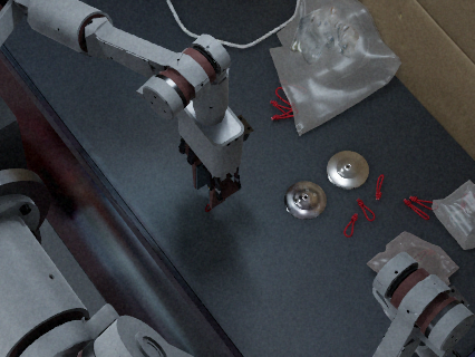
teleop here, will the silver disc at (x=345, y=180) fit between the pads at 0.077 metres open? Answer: yes
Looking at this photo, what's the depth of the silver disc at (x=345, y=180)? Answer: roughly 2.26 metres
